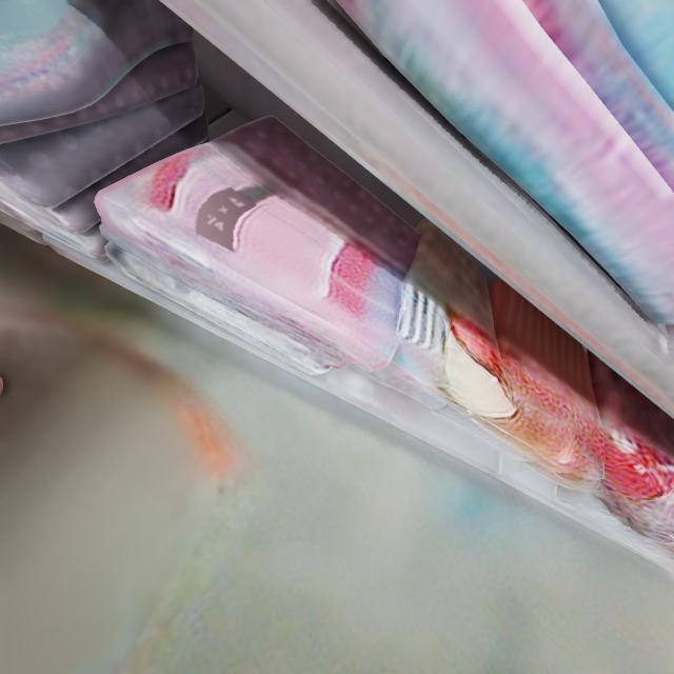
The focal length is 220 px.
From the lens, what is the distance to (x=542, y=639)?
1.849 feet

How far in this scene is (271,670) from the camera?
0.35m

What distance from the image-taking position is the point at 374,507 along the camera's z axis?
48.5 centimetres

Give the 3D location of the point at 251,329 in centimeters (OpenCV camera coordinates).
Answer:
(-11.2, -1.0, 28.6)

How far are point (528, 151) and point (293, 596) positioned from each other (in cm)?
64.5

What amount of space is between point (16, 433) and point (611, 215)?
67.8 centimetres

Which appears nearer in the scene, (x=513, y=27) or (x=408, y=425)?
(x=513, y=27)

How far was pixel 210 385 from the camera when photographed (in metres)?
0.42

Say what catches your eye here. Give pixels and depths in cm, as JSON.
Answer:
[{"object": "grey packet", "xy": [44, 175], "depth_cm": 19.7}, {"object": "pink packet", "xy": [325, 243], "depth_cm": 27.8}]

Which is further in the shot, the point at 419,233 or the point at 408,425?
the point at 408,425

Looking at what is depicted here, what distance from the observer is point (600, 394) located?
18.52 inches

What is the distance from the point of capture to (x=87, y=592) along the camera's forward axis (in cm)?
30.0

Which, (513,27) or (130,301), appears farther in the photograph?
(130,301)

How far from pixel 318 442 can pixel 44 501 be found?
1.330 ft

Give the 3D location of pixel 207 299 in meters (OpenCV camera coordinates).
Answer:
(-0.159, -0.046, 0.270)

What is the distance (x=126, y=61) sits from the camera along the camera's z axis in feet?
0.61

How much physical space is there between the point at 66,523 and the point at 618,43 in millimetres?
665

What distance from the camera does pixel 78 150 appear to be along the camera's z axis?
8.20 inches
